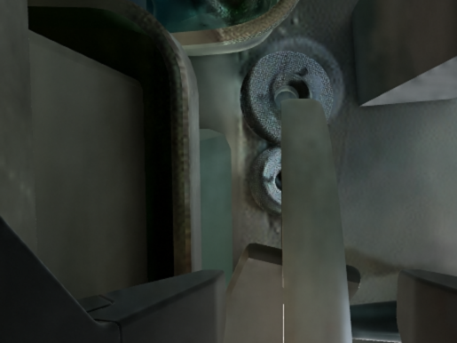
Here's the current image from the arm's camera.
With respect to the fingers, the spot at (x=236, y=292) is located on the left.
From where the picture was taken, the spot at (x=149, y=221) is about 35.9 centimeters away.
The spot at (x=140, y=44) has a depth from the camera of 35.1 centimeters.
The spot at (x=236, y=292) has a depth from the camera of 16.2 centimeters.
To face the spot at (x=140, y=44) head-on, the hand should translate 9.5 centimeters to the left and 7.5 centimeters up.
With respect to the gripper tips, the lateral displacement of the spot at (x=149, y=221) is 9.1 centimeters to the left.
